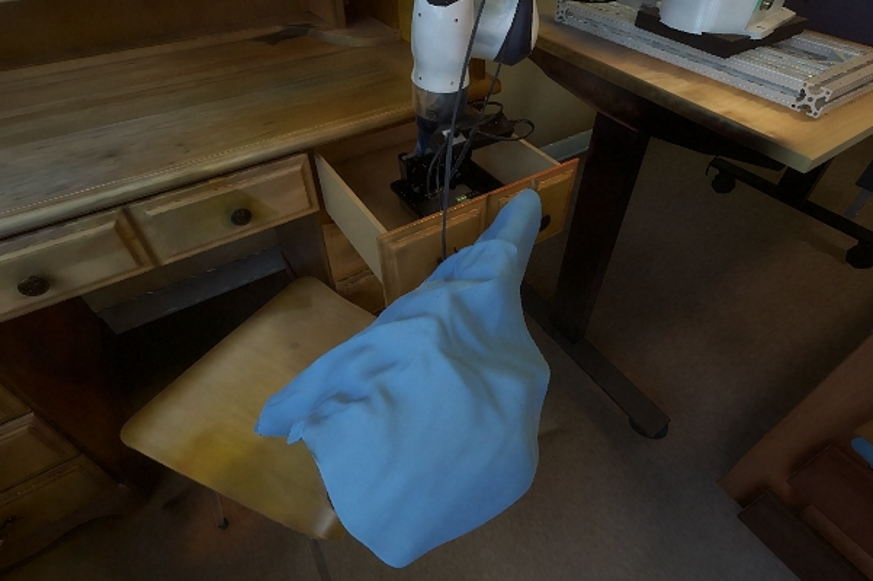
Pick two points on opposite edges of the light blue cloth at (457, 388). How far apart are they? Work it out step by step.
Actual span ~ 18.4 cm
Edges: (389, 305), (532, 480)
Apparent span = sqrt((532 - 389)**2 + (480 - 305)**2) = 226 px
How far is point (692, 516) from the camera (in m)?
1.02
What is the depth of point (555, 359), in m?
1.31
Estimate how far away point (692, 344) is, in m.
1.35
